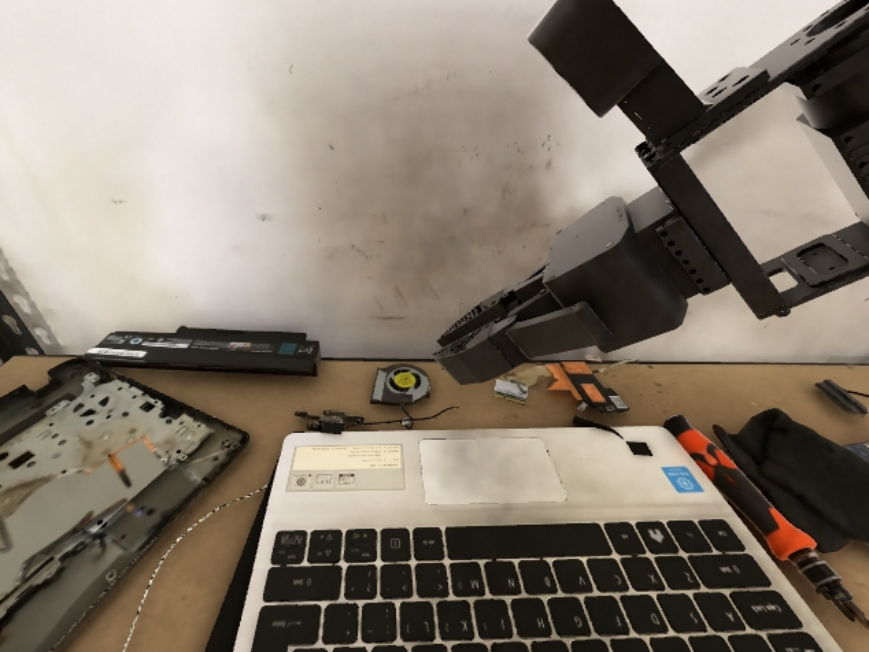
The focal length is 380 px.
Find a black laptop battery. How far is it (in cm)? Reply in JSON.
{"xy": [289, 355], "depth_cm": 33.9}
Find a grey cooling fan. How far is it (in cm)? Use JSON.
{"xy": [406, 385], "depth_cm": 32.6}
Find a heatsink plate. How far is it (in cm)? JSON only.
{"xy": [588, 386], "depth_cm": 32.3}
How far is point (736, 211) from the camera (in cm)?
29.6
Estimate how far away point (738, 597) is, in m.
0.195
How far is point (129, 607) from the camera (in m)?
0.204
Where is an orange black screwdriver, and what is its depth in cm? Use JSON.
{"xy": [769, 526], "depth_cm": 22.1}
